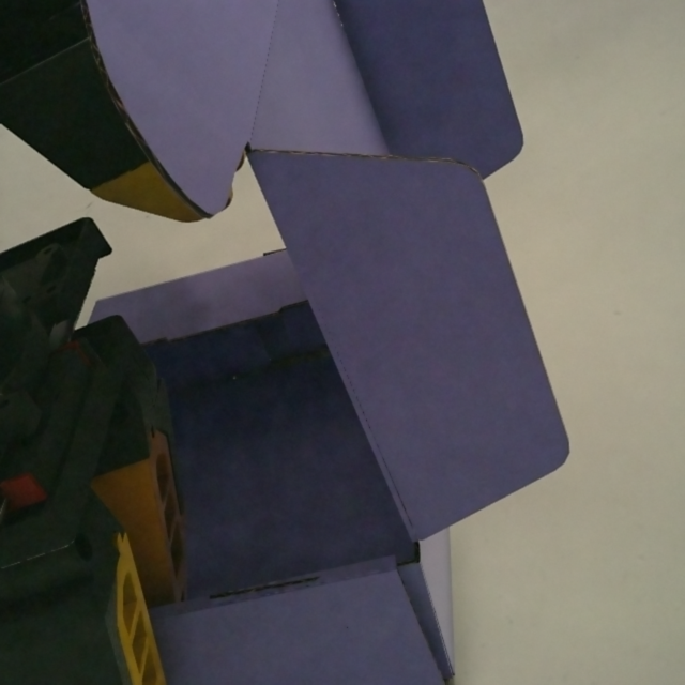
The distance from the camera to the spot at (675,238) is 43.9 cm.
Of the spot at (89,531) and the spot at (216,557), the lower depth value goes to the spot at (89,531).
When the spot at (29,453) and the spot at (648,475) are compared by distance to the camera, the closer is the spot at (29,453).
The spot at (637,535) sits 34.2 cm from the camera.
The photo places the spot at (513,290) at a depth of 26.2 cm.
